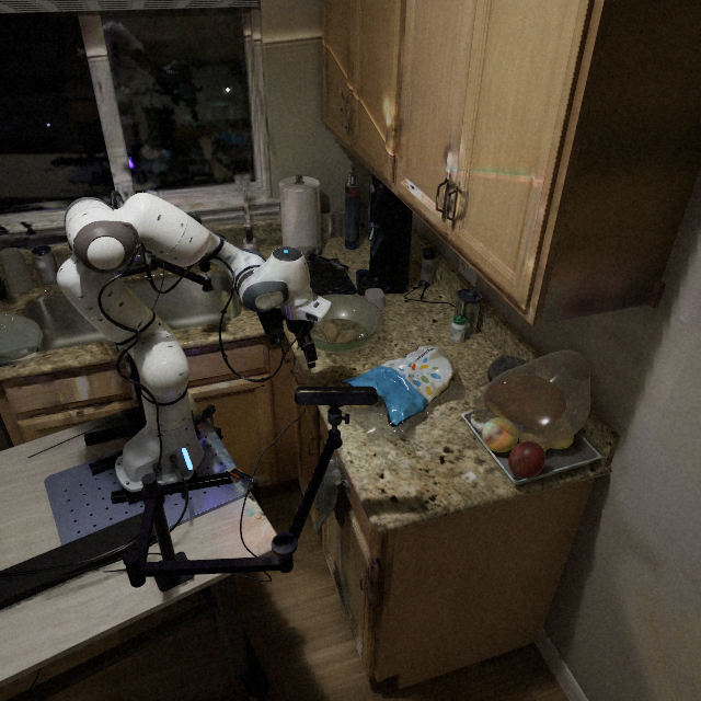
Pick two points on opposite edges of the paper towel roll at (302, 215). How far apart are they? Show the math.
True span ~ 15.7 cm
Edge pixels: (281, 217), (320, 215)
Apparent span = sqrt((320 - 281)**2 + (217 - 215)**2) = 39 px
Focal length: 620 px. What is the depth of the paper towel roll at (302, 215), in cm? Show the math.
Depth = focal length * true span / apparent span = 620 * 15.7 / 39 = 249.6 cm
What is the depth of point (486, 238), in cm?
139.1
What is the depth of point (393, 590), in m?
1.685
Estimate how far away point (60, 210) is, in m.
2.349
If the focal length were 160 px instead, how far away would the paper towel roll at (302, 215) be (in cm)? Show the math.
Depth = focal length * true span / apparent span = 160 * 15.7 / 39 = 64.4 cm
